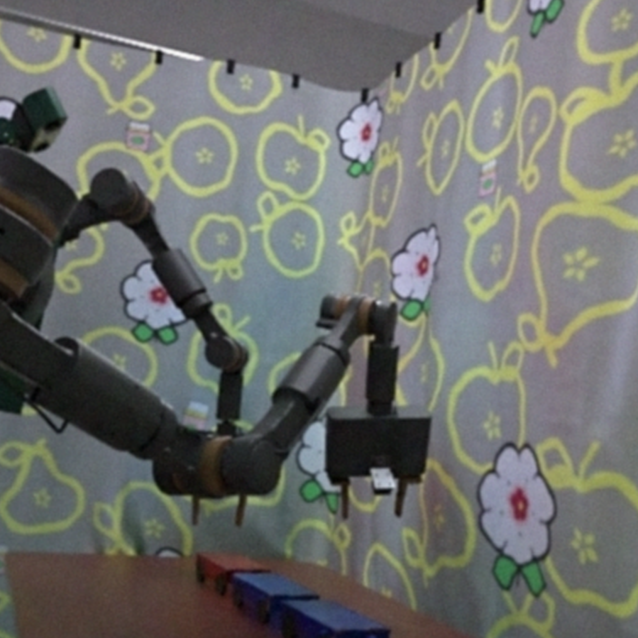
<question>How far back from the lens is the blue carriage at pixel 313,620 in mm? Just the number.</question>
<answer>986</answer>
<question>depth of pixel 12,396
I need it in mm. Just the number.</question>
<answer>968</answer>
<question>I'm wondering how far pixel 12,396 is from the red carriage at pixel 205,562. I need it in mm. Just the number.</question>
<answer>516</answer>
